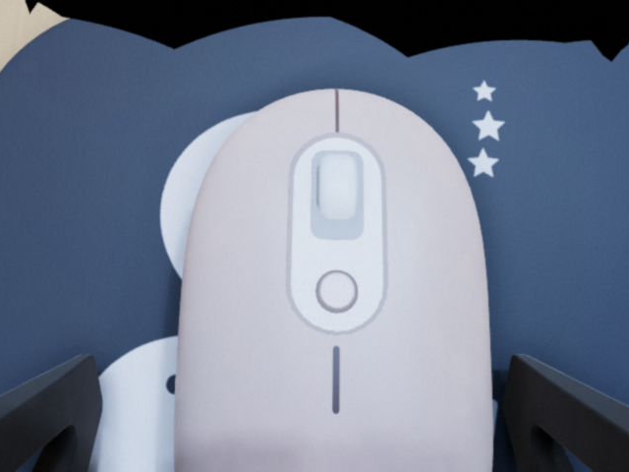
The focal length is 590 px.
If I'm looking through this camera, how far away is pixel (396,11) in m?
0.017 m.
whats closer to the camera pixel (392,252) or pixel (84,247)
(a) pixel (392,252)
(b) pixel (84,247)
a
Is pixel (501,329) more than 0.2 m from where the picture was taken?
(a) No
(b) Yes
a
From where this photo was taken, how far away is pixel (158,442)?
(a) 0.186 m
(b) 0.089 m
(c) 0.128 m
c
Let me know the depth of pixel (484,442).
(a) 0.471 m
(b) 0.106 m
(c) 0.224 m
b
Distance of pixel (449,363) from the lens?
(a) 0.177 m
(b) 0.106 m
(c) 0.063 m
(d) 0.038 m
b
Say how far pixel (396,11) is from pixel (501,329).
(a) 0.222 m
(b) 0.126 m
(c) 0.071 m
b
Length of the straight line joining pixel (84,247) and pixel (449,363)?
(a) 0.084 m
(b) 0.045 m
a
